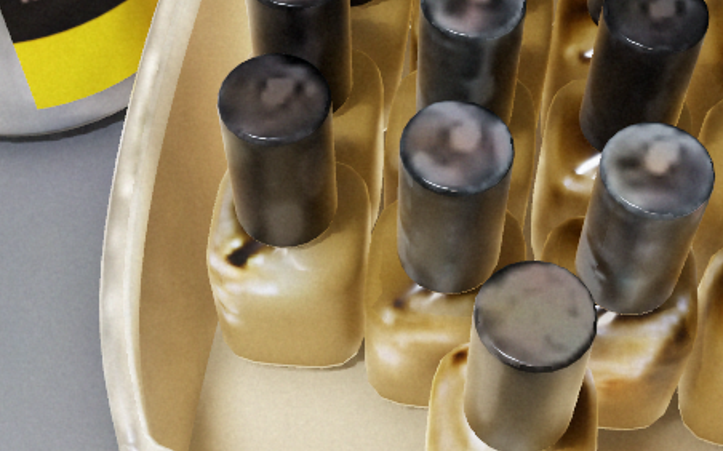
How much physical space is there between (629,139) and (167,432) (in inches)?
3.43

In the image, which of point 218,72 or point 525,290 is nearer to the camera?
point 525,290

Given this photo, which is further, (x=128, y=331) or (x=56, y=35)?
(x=56, y=35)

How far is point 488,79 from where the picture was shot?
19.8 centimetres

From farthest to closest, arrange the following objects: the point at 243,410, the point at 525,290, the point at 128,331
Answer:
the point at 243,410 > the point at 128,331 > the point at 525,290

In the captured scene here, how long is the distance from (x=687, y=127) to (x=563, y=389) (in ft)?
0.221

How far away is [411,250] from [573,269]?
0.027 metres

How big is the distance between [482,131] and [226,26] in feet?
0.239

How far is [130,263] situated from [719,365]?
90 mm

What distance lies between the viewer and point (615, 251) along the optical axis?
18.5cm

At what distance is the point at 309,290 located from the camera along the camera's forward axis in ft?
0.679

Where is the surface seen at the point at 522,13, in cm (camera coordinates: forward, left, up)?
(19.1, -2.3, 3.1)

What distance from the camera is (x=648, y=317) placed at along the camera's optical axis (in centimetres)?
20.0

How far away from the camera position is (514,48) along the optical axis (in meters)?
0.195

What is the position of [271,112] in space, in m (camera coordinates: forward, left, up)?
(0.183, 0.012, 0.015)

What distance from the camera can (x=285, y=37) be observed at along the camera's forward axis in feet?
0.650

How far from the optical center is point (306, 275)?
0.675 ft

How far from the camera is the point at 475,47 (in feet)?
0.625

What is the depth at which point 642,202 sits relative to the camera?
174mm

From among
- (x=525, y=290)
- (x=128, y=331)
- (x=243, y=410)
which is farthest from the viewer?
(x=243, y=410)

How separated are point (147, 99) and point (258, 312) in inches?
1.49

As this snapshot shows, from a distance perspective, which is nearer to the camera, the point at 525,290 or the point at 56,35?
the point at 525,290

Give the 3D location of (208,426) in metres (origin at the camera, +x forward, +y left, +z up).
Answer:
(0.228, 0.026, -0.034)
